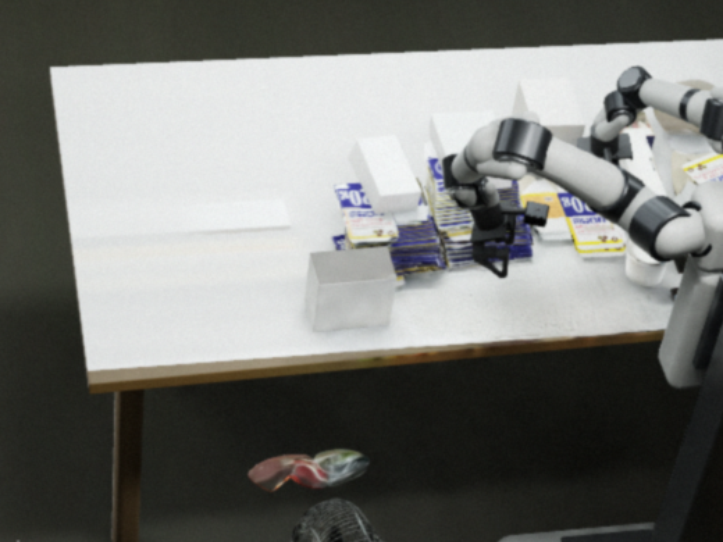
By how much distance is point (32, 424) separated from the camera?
4448 millimetres

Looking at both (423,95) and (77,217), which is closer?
(77,217)

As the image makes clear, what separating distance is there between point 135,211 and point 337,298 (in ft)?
1.63

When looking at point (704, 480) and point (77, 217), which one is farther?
point (77, 217)

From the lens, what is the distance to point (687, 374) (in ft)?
11.33

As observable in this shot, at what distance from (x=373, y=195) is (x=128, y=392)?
620 mm

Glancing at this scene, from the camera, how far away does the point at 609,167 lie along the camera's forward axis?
10.677 ft

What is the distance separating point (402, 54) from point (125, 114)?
25.41 inches

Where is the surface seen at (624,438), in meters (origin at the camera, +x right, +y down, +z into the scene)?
(0.617, 0.392, 4.604)

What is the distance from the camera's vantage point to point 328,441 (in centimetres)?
450.4

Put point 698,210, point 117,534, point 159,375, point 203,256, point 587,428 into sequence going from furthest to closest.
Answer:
point 587,428 → point 117,534 → point 203,256 → point 159,375 → point 698,210

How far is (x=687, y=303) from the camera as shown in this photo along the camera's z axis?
3369mm

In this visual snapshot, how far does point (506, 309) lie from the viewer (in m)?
3.79

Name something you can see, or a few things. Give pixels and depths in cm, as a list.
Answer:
- white block (399,191): 377.1 cm
- grey block (355,296): 364.5 cm

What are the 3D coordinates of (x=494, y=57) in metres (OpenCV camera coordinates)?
(0.294, -0.472, 4.344)

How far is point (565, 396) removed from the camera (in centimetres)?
467.8

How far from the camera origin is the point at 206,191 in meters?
3.94

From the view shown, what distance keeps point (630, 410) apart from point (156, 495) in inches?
45.37
